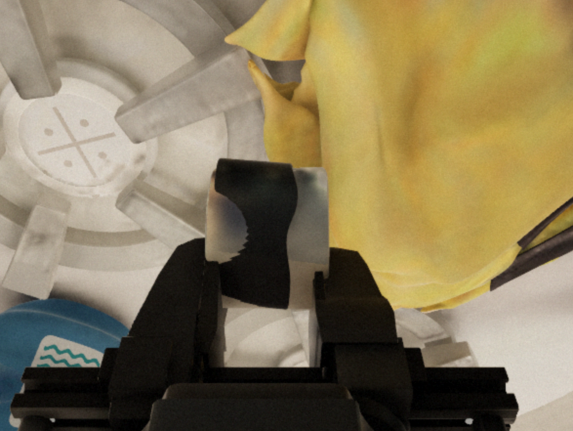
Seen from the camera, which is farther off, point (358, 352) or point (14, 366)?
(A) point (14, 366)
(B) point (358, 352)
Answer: (A) point (14, 366)
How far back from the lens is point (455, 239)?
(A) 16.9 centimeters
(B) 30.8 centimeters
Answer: (A) 16.9 centimeters
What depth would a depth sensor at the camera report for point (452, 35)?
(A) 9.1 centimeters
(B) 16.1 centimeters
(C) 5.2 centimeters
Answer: (B) 16.1 centimeters
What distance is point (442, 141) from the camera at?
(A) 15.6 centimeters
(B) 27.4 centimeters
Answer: (A) 15.6 centimeters
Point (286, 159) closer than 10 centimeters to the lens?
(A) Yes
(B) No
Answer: (B) No
